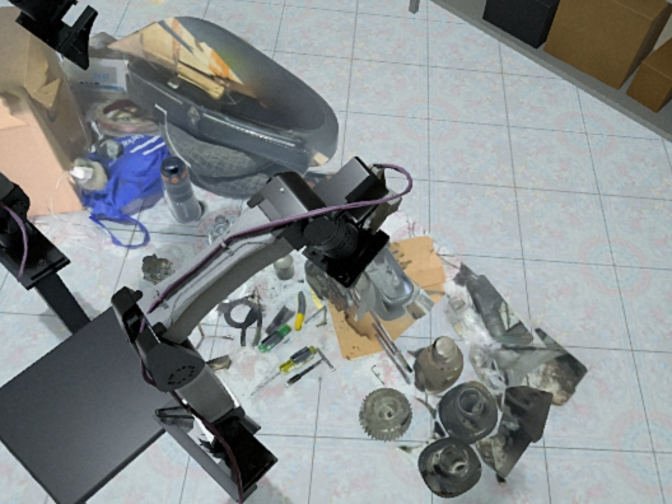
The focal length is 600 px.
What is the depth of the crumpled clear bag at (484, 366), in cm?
163.3
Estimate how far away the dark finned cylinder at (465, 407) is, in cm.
150.5
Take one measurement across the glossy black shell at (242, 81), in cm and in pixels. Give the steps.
Real size ≈ 29.9 cm
Edges: (208, 134), (262, 53)
Apparent size = √((262 − 208)² + (134 − 53)²) = 97 px
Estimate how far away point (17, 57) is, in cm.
148.4
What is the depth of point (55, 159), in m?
1.592
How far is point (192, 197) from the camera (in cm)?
173.5
